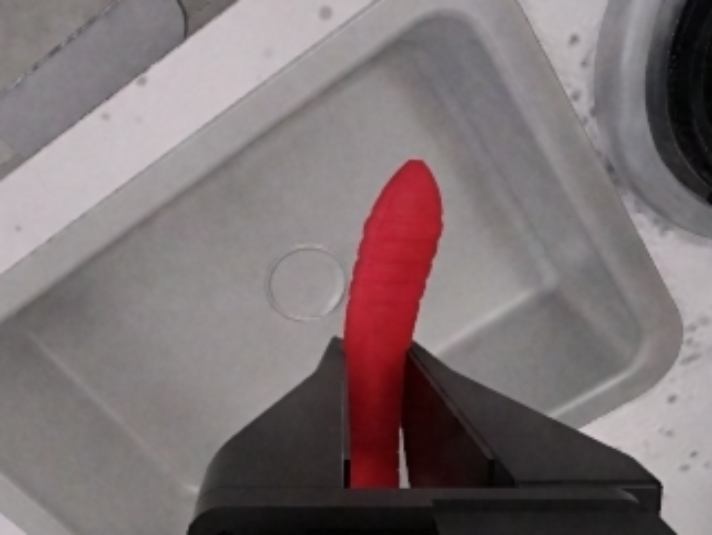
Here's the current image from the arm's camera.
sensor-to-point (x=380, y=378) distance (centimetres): 15.8
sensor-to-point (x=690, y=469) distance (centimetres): 31.2
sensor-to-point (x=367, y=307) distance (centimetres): 15.4
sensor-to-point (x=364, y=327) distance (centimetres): 15.5
